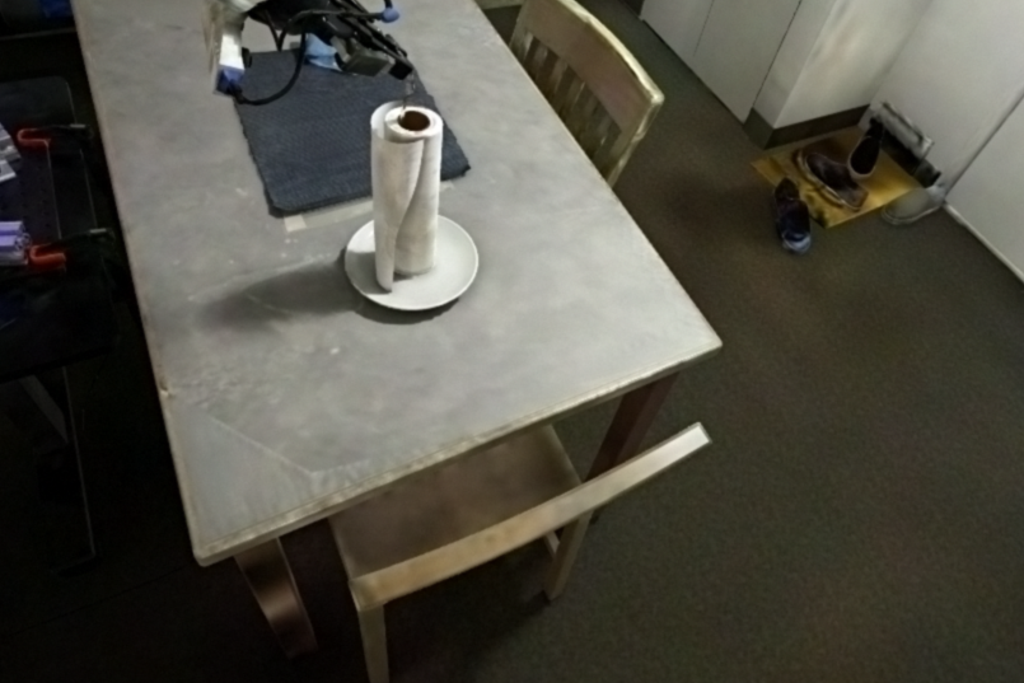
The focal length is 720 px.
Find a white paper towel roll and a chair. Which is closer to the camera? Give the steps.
White paper towel roll: pixel (397, 154), depth ≈ 88.1 cm
Chair: pixel (531, 487), depth ≈ 124.3 cm
Compare the depths: 88.1 < 124.3
Closer to the camera: white paper towel roll
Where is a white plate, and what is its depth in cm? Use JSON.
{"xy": [462, 272], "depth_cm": 110.9}
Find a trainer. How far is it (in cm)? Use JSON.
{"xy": [795, 233], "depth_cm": 237.4}
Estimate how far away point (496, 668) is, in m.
1.46
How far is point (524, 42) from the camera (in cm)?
156.3
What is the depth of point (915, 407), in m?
2.08
